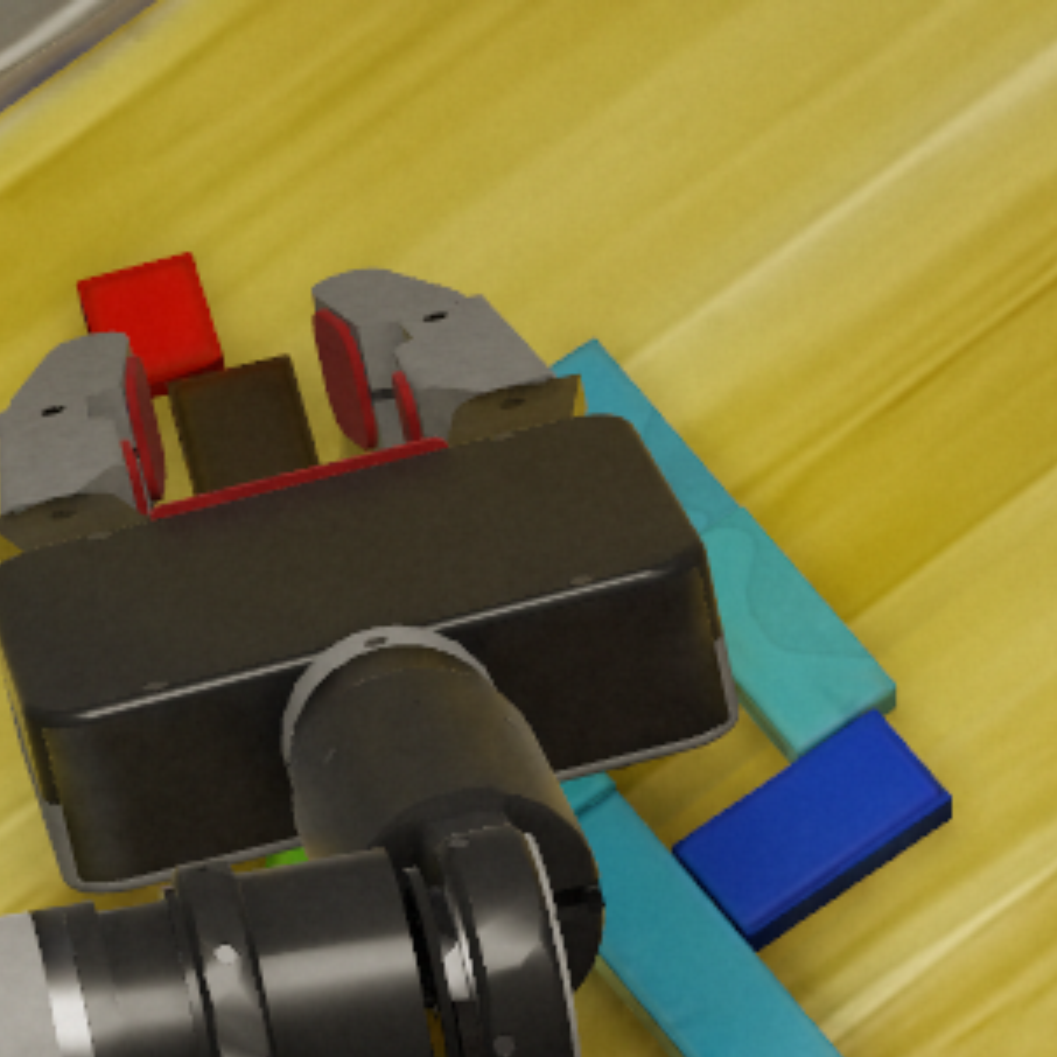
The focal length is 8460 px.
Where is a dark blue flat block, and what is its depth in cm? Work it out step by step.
Pixel: (848, 820)
Opposite edges: (710, 901), (917, 759)
Size in pixels = sqrt((917 - 710)**2 + (901 - 759)**2) = 251 px
Actual size ~ 5.9 cm
Depth = focal length * actual size / size in pixels = 8460 * 5.9 / 251 = 198.9 cm
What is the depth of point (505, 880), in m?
1.564
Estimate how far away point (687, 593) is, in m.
1.730
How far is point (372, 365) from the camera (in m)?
1.936
